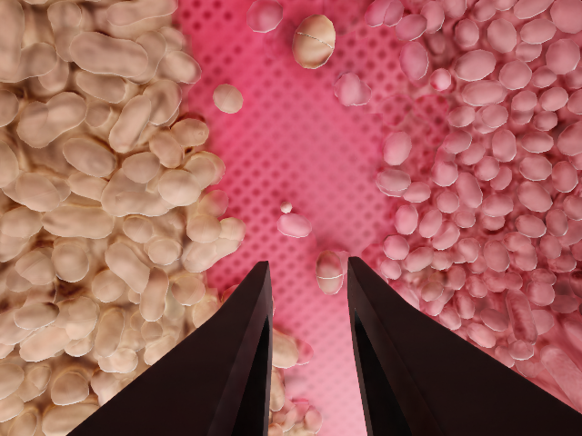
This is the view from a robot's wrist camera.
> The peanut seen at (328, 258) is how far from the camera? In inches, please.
7.0 in
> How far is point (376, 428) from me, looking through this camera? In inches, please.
3.6 in
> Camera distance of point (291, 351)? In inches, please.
7.4 in
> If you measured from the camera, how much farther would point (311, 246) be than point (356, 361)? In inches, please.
3.3 in
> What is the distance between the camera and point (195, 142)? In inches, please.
6.6 in
